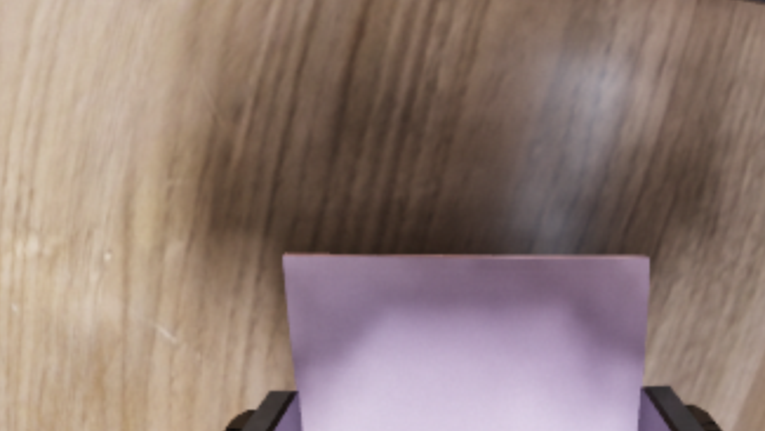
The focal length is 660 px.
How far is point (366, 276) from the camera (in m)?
0.137
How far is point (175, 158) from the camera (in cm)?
17.4
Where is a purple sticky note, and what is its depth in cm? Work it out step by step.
Position in the image: (495, 406)
Opposite edges: (301, 409), (637, 409)
Size in pixels = 637 - 301 = 336 px
Real size ≈ 7.6 cm
Depth = focal length · real size / size in pixels = 660 · 7.6 / 336 = 14.9 cm
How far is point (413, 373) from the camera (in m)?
0.139
